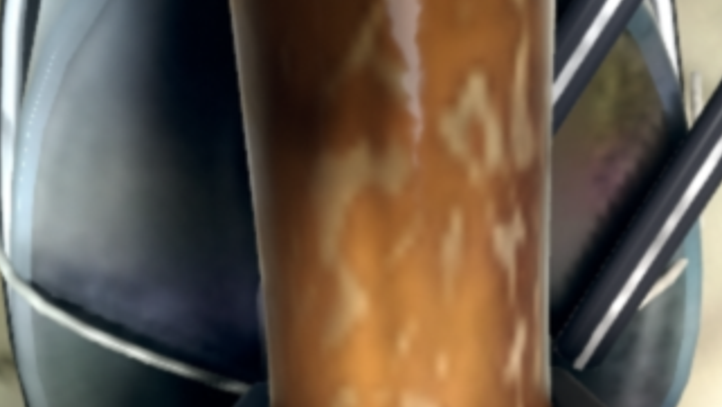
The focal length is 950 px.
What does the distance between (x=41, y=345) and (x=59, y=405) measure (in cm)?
1.0

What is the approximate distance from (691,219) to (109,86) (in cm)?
7.8

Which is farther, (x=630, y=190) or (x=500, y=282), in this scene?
(x=630, y=190)

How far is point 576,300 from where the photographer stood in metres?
0.140

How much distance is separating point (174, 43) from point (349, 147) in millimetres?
50

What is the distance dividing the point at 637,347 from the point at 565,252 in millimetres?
20

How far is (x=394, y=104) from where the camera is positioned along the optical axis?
82 millimetres

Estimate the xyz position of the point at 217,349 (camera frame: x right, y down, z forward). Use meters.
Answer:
(-0.021, 0.021, 0.139)

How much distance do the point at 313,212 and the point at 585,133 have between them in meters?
0.059

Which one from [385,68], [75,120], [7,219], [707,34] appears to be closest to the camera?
[385,68]

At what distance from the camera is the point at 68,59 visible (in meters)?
0.125

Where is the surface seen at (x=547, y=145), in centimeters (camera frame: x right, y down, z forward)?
(1.8, -0.6, 9.2)

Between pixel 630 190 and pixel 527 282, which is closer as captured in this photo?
pixel 527 282

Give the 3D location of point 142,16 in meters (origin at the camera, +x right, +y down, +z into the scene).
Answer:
(-0.028, -0.024, 0.123)

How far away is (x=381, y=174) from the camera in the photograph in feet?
0.272

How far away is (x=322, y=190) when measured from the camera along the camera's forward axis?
0.279 ft

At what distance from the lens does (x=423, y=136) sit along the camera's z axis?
0.082 meters

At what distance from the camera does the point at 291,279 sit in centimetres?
9.0

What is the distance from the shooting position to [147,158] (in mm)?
129

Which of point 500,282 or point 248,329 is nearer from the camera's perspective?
point 500,282

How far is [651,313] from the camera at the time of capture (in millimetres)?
141

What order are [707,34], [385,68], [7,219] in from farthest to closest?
[707,34] > [7,219] > [385,68]
